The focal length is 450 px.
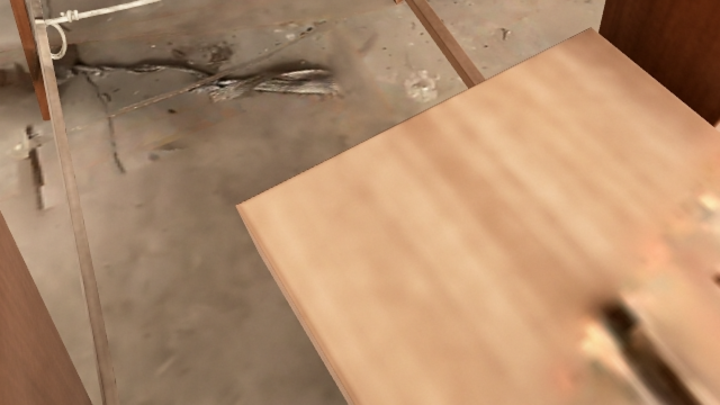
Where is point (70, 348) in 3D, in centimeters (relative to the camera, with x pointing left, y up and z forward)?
(34.0, -17.1, 52.7)

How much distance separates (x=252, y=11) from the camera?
30.95 inches

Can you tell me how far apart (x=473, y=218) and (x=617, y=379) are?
59 millimetres

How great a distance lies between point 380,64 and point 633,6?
555mm

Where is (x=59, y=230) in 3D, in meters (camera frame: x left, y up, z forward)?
(0.399, -0.036, 0.595)

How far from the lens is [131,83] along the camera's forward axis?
0.710 m

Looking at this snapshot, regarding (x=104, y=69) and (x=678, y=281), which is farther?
(x=104, y=69)

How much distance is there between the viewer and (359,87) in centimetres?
70.6

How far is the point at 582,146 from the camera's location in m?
0.161

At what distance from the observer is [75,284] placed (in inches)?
22.12

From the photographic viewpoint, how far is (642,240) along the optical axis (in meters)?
0.144

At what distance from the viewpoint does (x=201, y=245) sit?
58.5 centimetres

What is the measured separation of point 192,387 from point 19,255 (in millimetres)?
391

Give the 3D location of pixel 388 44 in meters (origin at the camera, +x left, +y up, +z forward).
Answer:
(-0.048, 0.263, 0.748)

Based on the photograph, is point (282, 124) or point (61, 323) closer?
point (61, 323)

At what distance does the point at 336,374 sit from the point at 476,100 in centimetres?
11.0

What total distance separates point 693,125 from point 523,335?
4.27 inches

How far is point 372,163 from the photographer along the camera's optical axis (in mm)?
156

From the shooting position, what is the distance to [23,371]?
13.6 centimetres

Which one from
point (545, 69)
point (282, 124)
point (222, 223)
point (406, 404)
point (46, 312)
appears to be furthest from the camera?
point (282, 124)

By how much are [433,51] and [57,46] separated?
24.61 inches

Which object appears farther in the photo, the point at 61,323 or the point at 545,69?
the point at 61,323

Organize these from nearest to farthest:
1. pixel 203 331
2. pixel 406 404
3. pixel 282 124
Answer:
1. pixel 406 404
2. pixel 203 331
3. pixel 282 124
